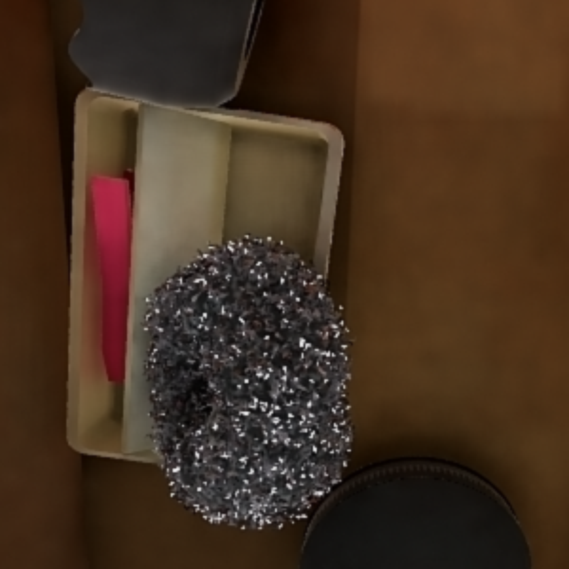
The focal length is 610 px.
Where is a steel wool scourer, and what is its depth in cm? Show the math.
Pixel: (217, 376)
Edge pixels: (245, 235), (254, 529)
Size in pixels = sqrt((254 - 245)**2 + (529 - 235)**2) = 294 px
Actual size ~ 7.5 cm
Distance from the camera = focal length * actual size / size in pixels = 610 * 7.5 / 294 = 15.6 cm
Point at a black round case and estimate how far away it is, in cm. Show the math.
Pixel: (412, 566)
Edge pixels: (299, 562), (530, 562)
Size in pixels = 530 - 299 = 231 px
Actual size ~ 7.3 cm
Distance from the camera = focal length * actual size / size in pixels = 610 * 7.3 / 231 = 19.3 cm
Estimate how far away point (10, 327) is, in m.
0.168
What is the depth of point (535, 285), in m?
0.199
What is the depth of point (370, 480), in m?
0.191
